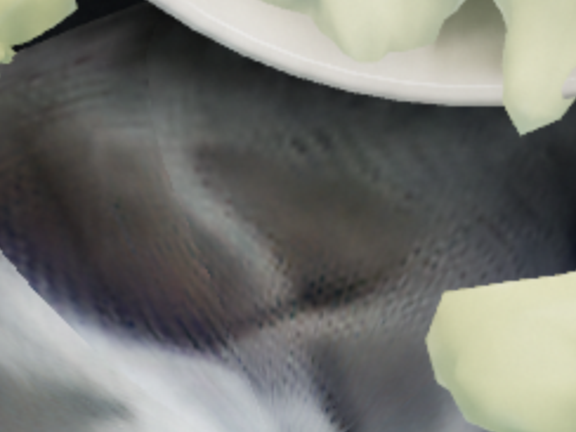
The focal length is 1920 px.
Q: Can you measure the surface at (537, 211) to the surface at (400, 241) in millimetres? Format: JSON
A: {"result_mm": 20}
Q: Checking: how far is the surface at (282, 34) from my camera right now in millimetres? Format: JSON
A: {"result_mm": 226}
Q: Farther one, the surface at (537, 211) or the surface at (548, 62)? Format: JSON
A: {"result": "surface at (537, 211)"}
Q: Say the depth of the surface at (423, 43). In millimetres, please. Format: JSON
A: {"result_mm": 232}
